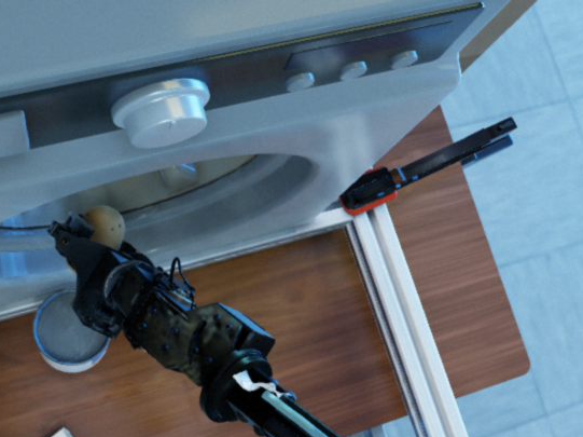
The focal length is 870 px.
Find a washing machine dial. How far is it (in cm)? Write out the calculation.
Pixel: (164, 123)
Edge pixels: (121, 127), (209, 98)
Size in the image = √((209 − 121)² + (127 − 98)²) = 93 px
Real size ≈ 4.7 cm
Distance from the camera = focal length × real size / size in the image = 870 × 4.7 / 93 = 44.0 cm
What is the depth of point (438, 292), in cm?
91.7
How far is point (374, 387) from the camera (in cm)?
87.7
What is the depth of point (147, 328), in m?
0.543
